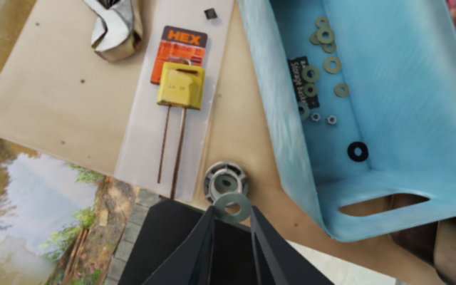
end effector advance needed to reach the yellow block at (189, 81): 95 millimetres
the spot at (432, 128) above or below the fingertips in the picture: Above
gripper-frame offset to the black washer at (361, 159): 154 millimetres right; 2 millimetres up; 74 millimetres forward
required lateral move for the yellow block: Left
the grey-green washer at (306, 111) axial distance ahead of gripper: 98 millimetres
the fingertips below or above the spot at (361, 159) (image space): Below
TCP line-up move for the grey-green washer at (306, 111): 92 millimetres right; 54 millimetres up
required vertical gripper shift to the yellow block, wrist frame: 87 millimetres up
